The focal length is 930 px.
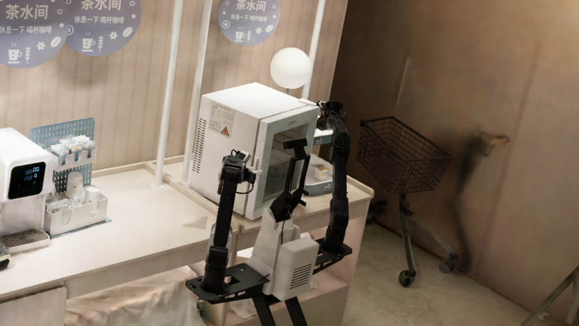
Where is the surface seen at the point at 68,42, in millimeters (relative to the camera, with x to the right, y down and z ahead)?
(-873, -476, 3669)

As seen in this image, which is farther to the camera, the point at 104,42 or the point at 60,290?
the point at 104,42

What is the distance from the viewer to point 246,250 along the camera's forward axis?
426.7 centimetres

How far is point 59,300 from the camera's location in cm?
333.7

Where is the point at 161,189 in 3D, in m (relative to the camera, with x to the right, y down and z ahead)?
(-0.565, 0.116, 4.123)

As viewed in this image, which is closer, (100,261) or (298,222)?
(100,261)

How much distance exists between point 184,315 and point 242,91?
1.005 meters

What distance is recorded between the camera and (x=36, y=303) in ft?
10.727

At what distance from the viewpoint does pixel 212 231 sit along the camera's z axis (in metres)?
3.388

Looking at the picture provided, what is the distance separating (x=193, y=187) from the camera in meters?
4.123

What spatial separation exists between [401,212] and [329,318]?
141.6 centimetres

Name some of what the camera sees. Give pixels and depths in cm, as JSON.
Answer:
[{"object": "paper cup", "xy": [93, 199], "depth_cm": 367.4}, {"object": "drip tray grid", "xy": [37, 234], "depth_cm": 350.5}]

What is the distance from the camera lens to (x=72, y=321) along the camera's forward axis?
3614 mm

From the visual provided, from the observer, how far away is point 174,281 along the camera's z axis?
12.951ft

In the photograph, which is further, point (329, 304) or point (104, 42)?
point (329, 304)

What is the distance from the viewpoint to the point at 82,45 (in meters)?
3.705

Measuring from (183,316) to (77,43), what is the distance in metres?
1.219

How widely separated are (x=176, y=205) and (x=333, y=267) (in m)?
1.063
